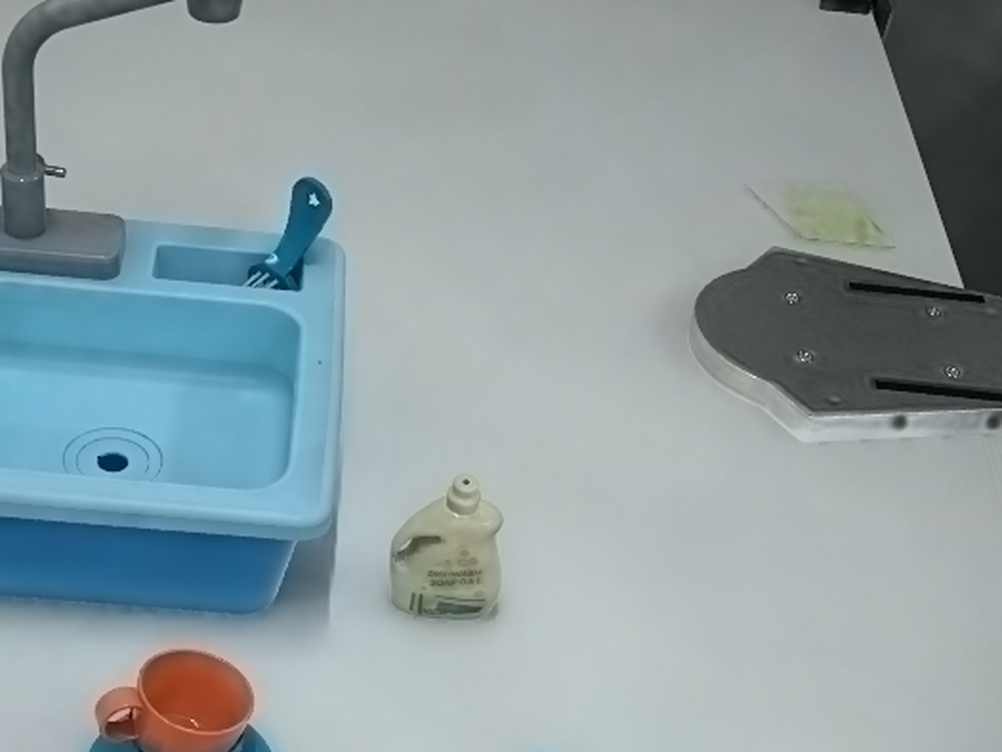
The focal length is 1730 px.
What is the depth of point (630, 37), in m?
1.50
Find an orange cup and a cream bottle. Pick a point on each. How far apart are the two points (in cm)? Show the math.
Orange cup: at (214, 697), depth: about 87.3 cm
Cream bottle: at (430, 584), depth: about 96.2 cm
Difference across the image: about 13.0 cm
Depth difference = 96.2 - 87.3 = 8.9 cm
Straight-line distance = sqrt(difference across the image^2 + depth difference^2) = sqrt(13.0^2 + 8.9^2) = 15.8 cm
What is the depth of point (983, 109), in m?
1.73
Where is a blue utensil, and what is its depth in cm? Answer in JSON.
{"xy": [277, 264], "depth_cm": 104.9}
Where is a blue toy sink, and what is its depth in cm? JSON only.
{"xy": [107, 312], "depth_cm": 103.6}
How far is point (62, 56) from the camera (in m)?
1.42
